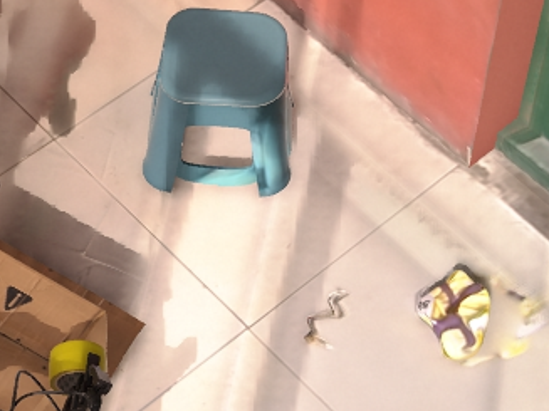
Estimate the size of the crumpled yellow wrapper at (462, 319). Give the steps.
True size ≈ 15.0 cm
Opposite edges: (436, 287), (482, 343)
Size in pixels = √((482 − 436)² + (343 − 287)²) = 72 px
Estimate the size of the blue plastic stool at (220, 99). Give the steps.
True size ≈ 35.5 cm
Opposite edges: (216, 184), (225, 10)
Size in pixels = √((225 − 216)² + (184 − 10)²) = 174 px
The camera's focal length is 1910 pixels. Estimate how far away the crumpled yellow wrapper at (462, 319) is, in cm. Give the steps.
Distance = focal length × true size / size in pixels = 1910 × 15.0 / 72 = 397.9 cm
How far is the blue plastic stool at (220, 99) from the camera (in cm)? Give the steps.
Distance = focal length × true size / size in pixels = 1910 × 35.5 / 174 = 389.7 cm
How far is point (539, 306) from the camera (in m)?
3.806
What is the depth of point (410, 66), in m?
3.965
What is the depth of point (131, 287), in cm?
376.4
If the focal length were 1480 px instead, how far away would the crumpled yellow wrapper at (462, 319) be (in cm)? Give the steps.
Distance = focal length × true size / size in pixels = 1480 × 15.0 / 72 = 308.3 cm
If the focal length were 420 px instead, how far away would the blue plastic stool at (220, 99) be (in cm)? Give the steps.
Distance = focal length × true size / size in pixels = 420 × 35.5 / 174 = 85.7 cm
